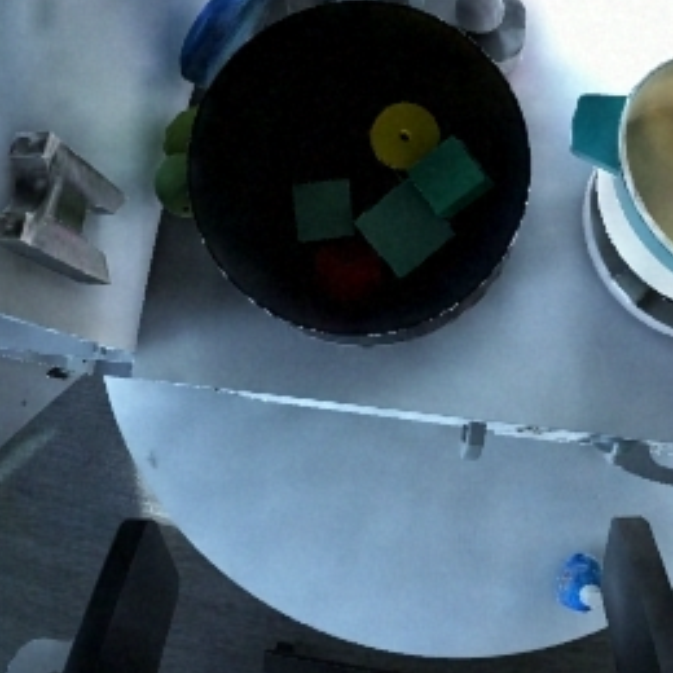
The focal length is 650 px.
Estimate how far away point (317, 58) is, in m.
0.315
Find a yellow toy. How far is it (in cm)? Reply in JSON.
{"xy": [386, 120], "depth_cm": 32.3}
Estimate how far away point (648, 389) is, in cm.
33.9
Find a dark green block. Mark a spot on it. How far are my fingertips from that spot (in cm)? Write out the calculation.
Where the fingertips would meet: pixel (385, 505), depth ≈ 13.0 cm
Dark green block: pixel (397, 239), depth ≈ 34.0 cm
Forward = object depth - fingertip depth = 34.0 - 13.0 = 21.0 cm
Right of the fingertips ≈ -0.9 cm
Down from the fingertips ≈ -11.2 cm
Distance = √(forward² + right² + down²) = √(21.0² + (-0.9)² + (-11.2)²) = 23.8 cm
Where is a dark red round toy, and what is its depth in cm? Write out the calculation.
Position in the image: (355, 265)
Edge pixels: (315, 269), (380, 269)
Span in the image = 380 - 315 = 65 px
Real span ≈ 3.6 cm
Distance from the camera = focal length · real span / span in the image = 650 · 3.6 / 65 = 36.0 cm
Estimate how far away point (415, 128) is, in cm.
32.7
